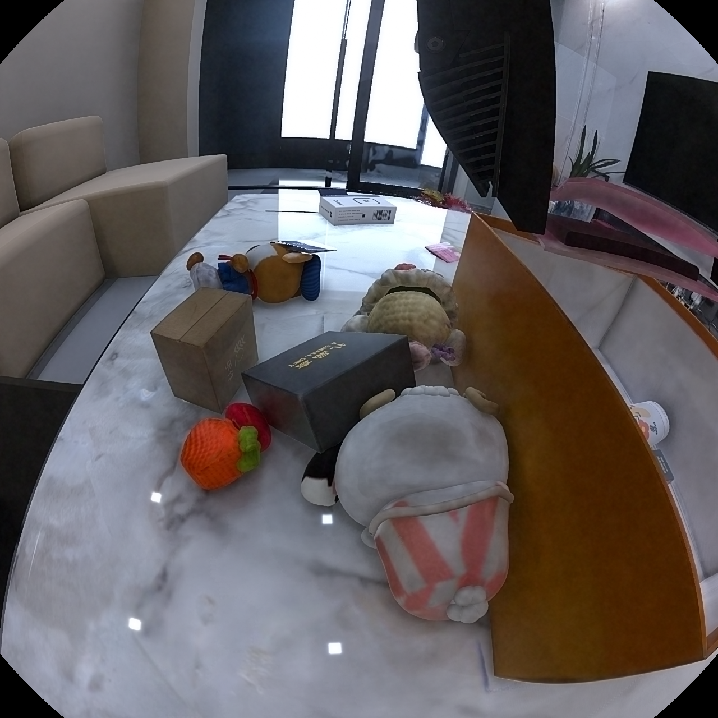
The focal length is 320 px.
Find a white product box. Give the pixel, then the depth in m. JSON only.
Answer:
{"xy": [366, 209], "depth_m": 0.490}

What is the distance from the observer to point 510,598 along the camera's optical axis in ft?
0.350

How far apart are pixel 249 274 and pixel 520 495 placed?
264mm

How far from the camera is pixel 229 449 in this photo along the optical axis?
14.4 centimetres

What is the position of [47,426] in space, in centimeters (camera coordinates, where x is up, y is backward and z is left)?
(-9.2, -28.3, 42.7)

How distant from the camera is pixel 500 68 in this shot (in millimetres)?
53

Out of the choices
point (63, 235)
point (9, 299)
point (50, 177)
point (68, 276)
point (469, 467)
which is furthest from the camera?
point (50, 177)

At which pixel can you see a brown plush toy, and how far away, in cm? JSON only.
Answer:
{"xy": [279, 272], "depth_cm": 27.1}

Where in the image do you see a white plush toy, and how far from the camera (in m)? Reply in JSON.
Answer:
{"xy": [432, 543], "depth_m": 0.100}

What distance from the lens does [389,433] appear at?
0.130m

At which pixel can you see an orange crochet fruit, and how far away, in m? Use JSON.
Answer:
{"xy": [226, 448], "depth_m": 0.144}

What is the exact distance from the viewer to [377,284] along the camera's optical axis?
0.212 metres

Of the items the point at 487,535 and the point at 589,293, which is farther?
the point at 589,293

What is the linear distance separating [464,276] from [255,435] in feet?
0.648

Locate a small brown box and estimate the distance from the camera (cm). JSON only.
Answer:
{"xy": [187, 354], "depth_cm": 16.4}

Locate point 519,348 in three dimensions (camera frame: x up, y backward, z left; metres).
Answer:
(0.006, -0.150, -0.082)

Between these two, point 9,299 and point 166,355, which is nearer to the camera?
point 166,355

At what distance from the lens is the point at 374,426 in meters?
0.133

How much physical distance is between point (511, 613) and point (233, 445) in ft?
0.515

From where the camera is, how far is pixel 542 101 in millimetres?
55

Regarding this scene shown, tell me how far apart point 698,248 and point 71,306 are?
1377 millimetres

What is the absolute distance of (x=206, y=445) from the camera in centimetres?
14.7
